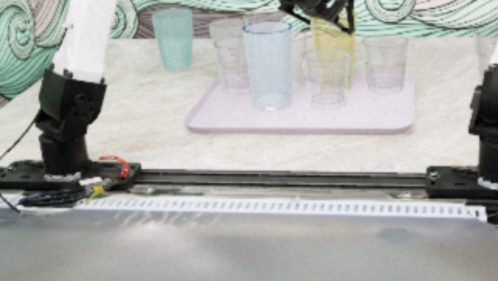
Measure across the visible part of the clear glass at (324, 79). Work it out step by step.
Real size ~ 7.3 cm
Opposite edges: (306, 79), (349, 79)
Size in pixels = 349 - 306 = 43 px
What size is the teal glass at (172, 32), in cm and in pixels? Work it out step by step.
Real size ~ 13.3 cm
Opposite edges: (172, 8), (172, 71)
Size in pixels = 71 - 8 = 63 px
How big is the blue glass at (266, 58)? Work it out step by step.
Real size ~ 15.8 cm
Opposite edges: (266, 20), (266, 110)
Size in pixels = 110 - 20 = 90 px
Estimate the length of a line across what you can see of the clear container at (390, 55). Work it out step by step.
Real size ~ 7.3 cm
Opposite edges: (364, 63), (406, 63)
Size in pixels = 406 - 364 = 42 px
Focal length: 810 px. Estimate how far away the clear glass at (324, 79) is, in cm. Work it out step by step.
Distance = focal length * real size / size in pixels = 810 * 7.3 / 43 = 137.5 cm
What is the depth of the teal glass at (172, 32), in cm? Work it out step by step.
Distance = focal length * real size / size in pixels = 810 * 13.3 / 63 = 171.0 cm
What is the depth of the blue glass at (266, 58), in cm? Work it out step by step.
Distance = focal length * real size / size in pixels = 810 * 15.8 / 90 = 142.2 cm
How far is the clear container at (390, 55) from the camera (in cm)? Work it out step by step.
Distance = focal length * real size / size in pixels = 810 * 7.3 / 42 = 140.8 cm
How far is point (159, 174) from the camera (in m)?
1.165
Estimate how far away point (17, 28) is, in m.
1.638
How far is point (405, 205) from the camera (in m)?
1.044
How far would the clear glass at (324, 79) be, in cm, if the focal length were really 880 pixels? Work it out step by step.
Distance = focal length * real size / size in pixels = 880 * 7.3 / 43 = 149.4 cm
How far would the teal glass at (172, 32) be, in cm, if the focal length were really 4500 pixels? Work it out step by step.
Distance = focal length * real size / size in pixels = 4500 * 13.3 / 63 = 950.0 cm
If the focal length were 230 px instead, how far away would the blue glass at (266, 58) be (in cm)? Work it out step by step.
Distance = focal length * real size / size in pixels = 230 * 15.8 / 90 = 40.4 cm
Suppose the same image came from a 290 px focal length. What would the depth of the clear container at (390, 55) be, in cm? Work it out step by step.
Distance = focal length * real size / size in pixels = 290 * 7.3 / 42 = 50.4 cm
